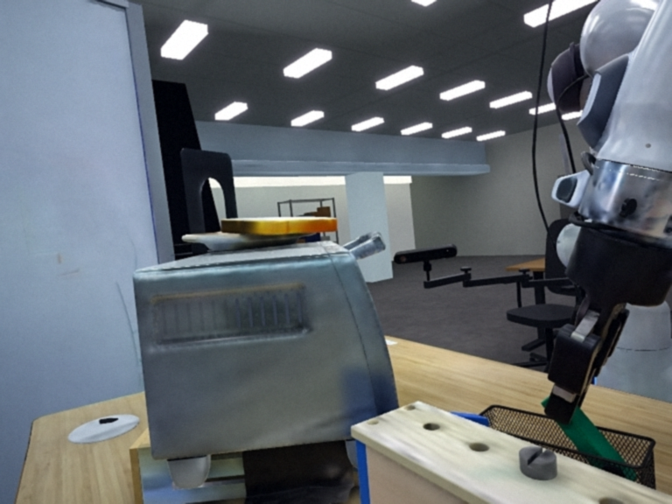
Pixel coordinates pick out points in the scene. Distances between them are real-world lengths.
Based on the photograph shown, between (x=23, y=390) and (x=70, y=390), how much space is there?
0.105 metres

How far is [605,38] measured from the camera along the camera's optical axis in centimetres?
54.9

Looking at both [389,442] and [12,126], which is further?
[12,126]

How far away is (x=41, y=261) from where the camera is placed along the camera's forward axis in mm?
1114

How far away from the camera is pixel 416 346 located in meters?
0.978

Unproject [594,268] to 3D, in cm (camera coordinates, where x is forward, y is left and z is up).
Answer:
(35.4, -20.6, -1.3)

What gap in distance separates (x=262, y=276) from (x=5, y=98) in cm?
106.7

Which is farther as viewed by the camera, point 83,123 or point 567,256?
point 83,123

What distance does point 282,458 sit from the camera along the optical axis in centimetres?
45.1

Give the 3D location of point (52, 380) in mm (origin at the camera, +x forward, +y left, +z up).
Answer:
(1122, 716, -324)

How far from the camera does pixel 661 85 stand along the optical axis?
0.307 meters

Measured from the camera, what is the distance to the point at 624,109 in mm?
334

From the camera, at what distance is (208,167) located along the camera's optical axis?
688 millimetres

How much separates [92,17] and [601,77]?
133.2 cm

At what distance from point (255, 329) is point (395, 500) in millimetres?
183

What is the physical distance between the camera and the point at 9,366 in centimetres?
105.6

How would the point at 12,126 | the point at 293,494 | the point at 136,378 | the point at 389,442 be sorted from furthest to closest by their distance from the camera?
the point at 136,378 > the point at 12,126 > the point at 293,494 > the point at 389,442
